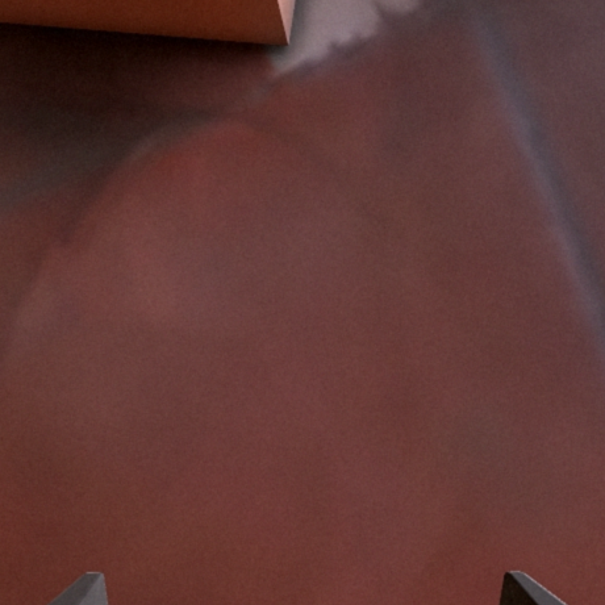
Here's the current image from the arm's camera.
Give the depth of point (142,17) relative to the camera.
(1) 12.0 cm
(2) 17.8 cm
(2)
Depth to point (83,601), please.
(1) 9.0 cm
(2) 6.3 cm
(3) 12.8 cm
(1)
Distance of point (550,601) from the lens?
(1) 3.3 cm
(2) 5.4 cm
(3) 9.0 cm
(3)
